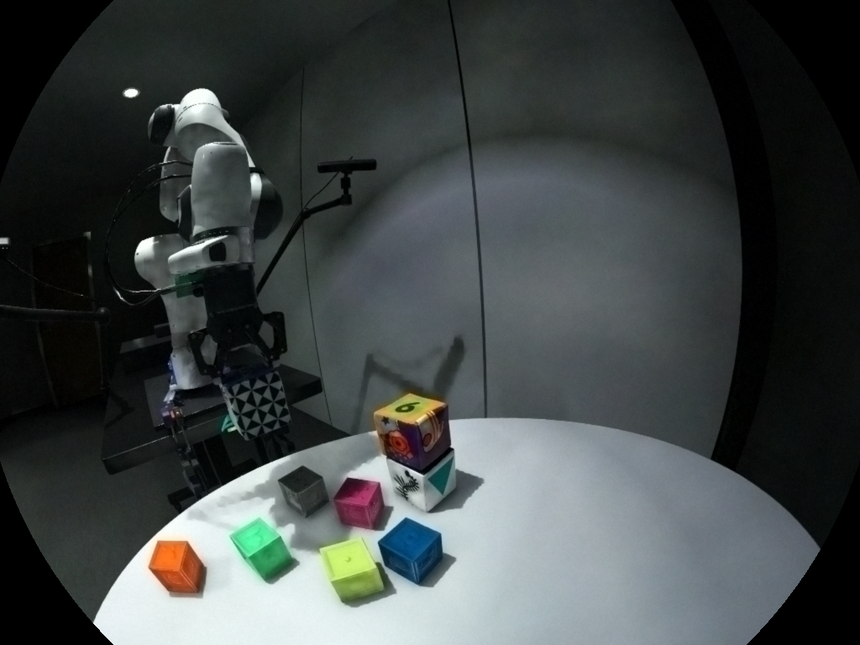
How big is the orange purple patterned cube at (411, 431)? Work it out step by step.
True span ≈ 10.3 cm
Edges: (378, 434), (449, 428)
Span in pixels = √((449 - 378)² + (434 - 428)²) = 71 px
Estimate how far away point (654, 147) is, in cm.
70.2
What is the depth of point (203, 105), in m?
0.38
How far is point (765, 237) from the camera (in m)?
0.54
